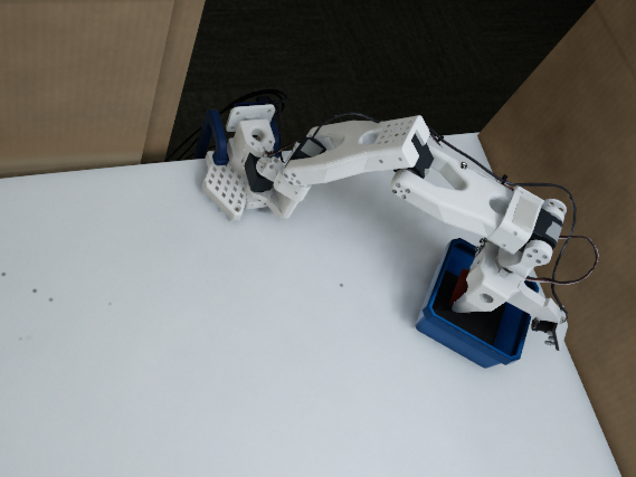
far object the spot at pixel 493,35 vs the spot at pixel 0,381:
the spot at pixel 493,35
the spot at pixel 26,383 compared to the spot at pixel 474,435, nearer:
the spot at pixel 26,383
range to the spot at pixel 196,238:
32.2 in
depth reading for the spot at pixel 537,312:
30.0 in
the spot at pixel 218,168 camera distance:
33.3 in
